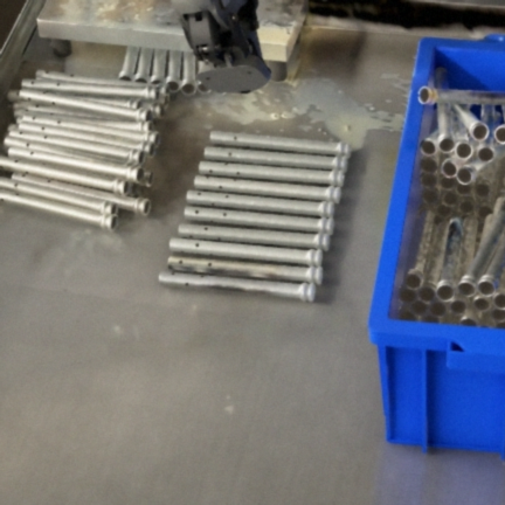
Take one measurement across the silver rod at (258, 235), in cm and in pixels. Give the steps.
Physical size: about 12.9 cm
Opposite edges: (178, 228), (329, 242)
Apparent size = sqrt((329 - 178)^2 + (242 - 228)^2) = 152 px
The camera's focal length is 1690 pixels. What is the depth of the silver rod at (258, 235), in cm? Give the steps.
Depth = focal length * physical size / apparent size = 1690 * 12.9 / 152 = 143.4 cm
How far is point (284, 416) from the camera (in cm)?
128.4
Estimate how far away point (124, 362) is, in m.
1.321
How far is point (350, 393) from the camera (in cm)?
130.4
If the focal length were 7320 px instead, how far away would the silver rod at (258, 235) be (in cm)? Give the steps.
Depth = focal length * physical size / apparent size = 7320 * 12.9 / 152 = 621.2 cm
